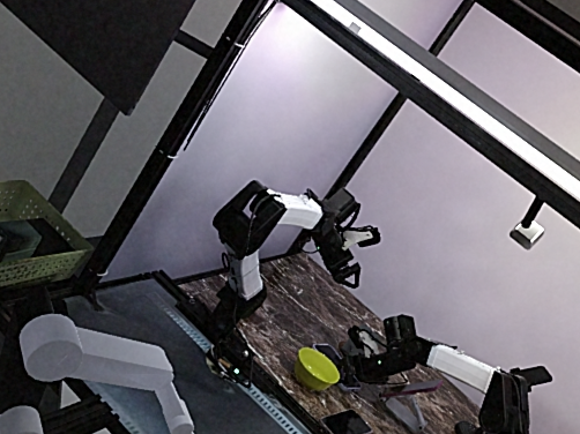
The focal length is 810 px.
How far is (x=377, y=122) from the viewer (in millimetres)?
2426

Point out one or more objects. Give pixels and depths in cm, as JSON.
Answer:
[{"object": "phone stand", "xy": [409, 419], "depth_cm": 202.1}, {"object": "lime green bowl", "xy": [317, 368], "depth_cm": 194.4}, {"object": "black phone", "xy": [356, 427], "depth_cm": 183.8}]

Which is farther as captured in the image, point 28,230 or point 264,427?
point 264,427

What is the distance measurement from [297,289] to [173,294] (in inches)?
19.72

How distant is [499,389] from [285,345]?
21.90 inches

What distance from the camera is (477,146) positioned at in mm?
1283

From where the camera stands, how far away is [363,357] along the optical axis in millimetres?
1936

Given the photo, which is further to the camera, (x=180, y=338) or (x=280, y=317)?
(x=280, y=317)

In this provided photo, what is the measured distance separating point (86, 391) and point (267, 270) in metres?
0.93

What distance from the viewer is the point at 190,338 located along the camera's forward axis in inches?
69.41

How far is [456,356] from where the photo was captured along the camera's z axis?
5.803ft

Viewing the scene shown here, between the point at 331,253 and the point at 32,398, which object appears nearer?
the point at 32,398

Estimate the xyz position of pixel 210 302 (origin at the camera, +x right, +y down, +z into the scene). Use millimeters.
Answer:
(-191, 208, 1955)

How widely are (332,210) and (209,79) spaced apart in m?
0.48

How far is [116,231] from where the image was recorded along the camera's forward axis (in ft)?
5.29

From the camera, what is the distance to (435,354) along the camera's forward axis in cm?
180.0

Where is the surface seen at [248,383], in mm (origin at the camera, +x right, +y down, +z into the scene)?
(-85, 347, 1686)

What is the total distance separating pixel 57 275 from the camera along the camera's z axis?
1.64 meters
